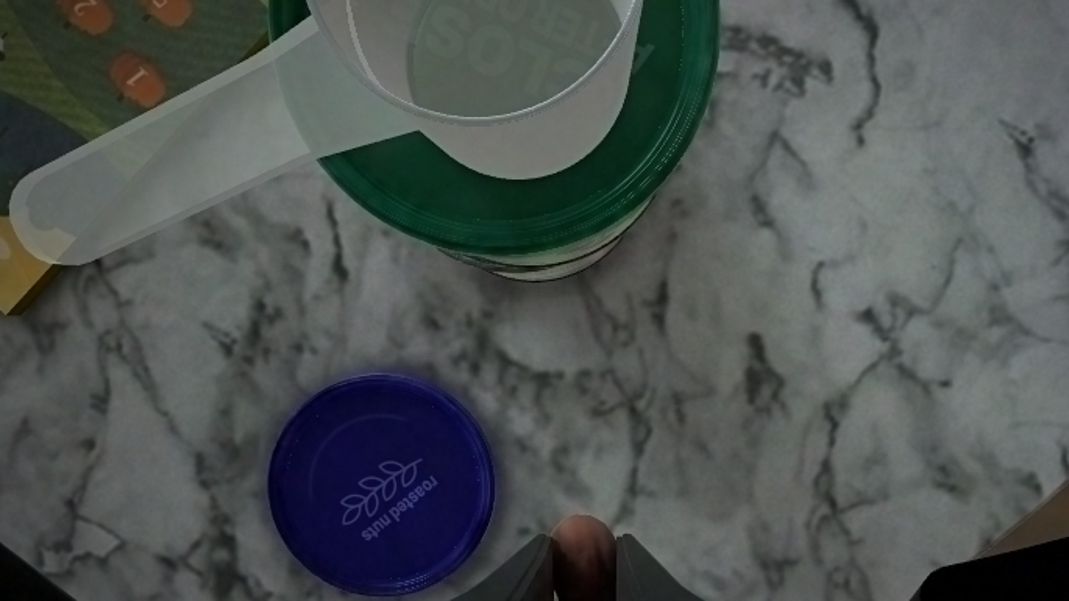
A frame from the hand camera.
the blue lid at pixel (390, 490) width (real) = 86 mm
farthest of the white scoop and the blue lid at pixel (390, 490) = the blue lid
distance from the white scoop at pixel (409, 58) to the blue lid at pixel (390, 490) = 176 mm
